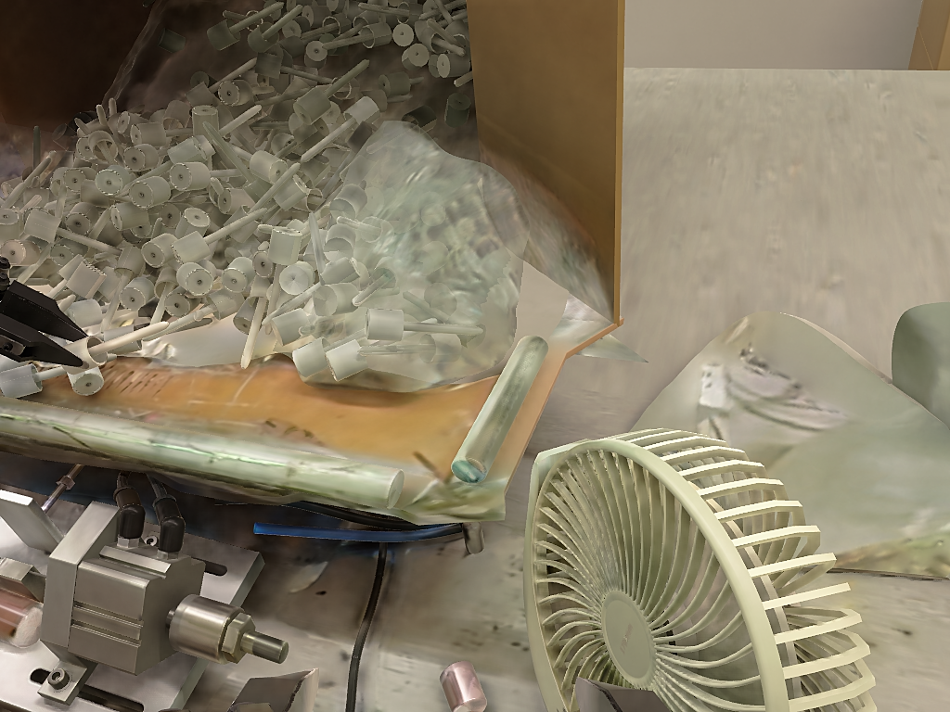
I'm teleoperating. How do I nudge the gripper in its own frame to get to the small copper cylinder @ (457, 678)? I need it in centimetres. 1.2 right, 7.4 down, 24.7 forward
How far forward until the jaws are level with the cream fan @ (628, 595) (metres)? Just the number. 0.113
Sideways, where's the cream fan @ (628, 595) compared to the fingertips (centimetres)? 7.6 right
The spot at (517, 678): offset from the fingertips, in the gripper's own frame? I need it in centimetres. 4.7 right, 7.9 down, 26.5 forward
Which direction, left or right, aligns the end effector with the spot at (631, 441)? right
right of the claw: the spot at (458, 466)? Yes
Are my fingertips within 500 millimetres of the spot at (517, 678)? Yes
